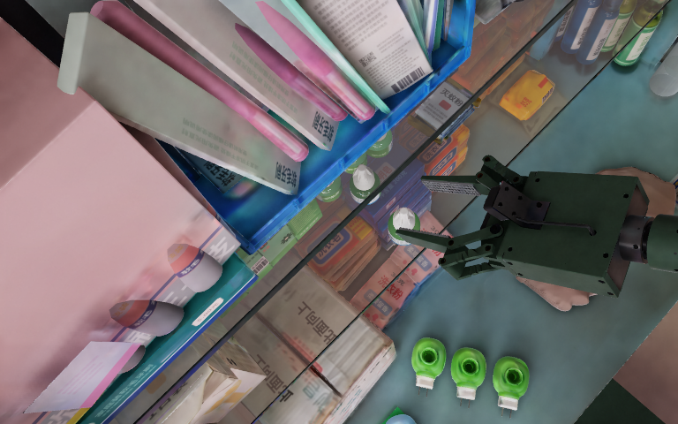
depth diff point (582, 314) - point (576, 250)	452 millimeters
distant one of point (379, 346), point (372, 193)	point (379, 346)
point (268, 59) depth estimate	293 millimeters
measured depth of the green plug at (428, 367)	843 millimeters
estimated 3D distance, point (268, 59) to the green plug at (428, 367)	668 millimeters
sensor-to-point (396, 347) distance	894 millimeters
